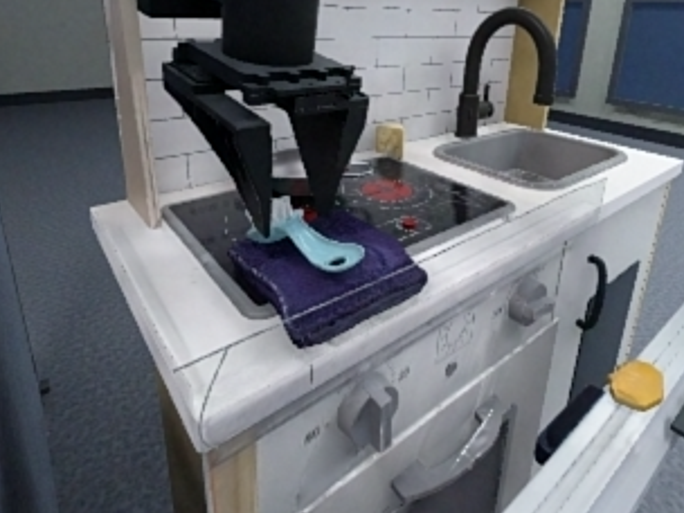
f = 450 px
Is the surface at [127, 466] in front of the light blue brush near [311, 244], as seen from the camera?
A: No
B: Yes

A

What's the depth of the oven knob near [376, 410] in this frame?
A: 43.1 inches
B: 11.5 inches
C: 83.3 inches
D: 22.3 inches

B

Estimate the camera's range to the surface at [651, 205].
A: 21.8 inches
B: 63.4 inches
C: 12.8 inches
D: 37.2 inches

A

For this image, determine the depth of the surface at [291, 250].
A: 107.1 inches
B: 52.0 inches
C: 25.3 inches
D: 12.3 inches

D

